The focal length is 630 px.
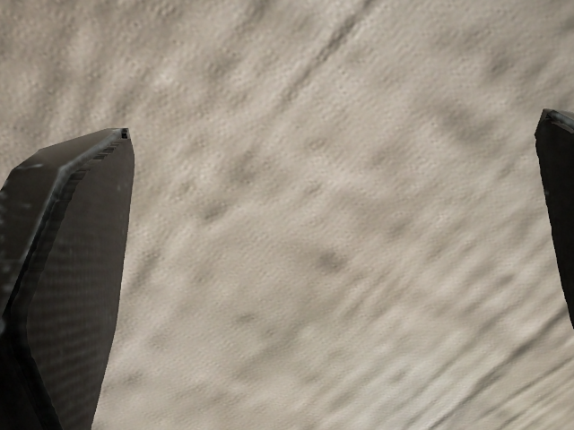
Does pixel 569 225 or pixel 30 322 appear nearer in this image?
pixel 30 322

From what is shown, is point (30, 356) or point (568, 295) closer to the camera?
point (30, 356)

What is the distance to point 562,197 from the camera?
3.64 inches

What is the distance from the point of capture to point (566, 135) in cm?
9.2

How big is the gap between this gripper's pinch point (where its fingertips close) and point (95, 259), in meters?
0.04

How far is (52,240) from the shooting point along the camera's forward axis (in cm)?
6.7

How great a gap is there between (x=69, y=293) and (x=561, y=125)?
0.239ft

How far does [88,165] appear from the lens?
82 millimetres

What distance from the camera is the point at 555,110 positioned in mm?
99

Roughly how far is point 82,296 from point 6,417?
0.053 feet

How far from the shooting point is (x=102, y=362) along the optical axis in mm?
85

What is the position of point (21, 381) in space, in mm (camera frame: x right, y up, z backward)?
(-26, -16, -62)

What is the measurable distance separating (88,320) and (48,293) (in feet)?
0.05

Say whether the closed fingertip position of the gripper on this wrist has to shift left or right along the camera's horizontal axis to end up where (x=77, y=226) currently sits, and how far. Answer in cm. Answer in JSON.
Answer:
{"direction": "left", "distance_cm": 3.2}

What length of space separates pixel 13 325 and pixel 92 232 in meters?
0.02

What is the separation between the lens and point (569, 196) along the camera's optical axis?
91 millimetres

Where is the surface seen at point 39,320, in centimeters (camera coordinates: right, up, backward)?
(-2.4, -1.0, -6.3)

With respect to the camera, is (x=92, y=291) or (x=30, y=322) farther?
(x=92, y=291)

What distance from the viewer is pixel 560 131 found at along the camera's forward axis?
9.3cm

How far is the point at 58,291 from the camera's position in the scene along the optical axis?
68 millimetres

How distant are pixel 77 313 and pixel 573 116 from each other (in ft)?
0.25

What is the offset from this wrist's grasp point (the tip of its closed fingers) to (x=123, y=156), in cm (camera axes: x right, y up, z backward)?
(-3.2, -0.4, 0.9)

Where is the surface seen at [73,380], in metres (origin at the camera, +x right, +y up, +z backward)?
(-0.025, -0.019, -0.073)
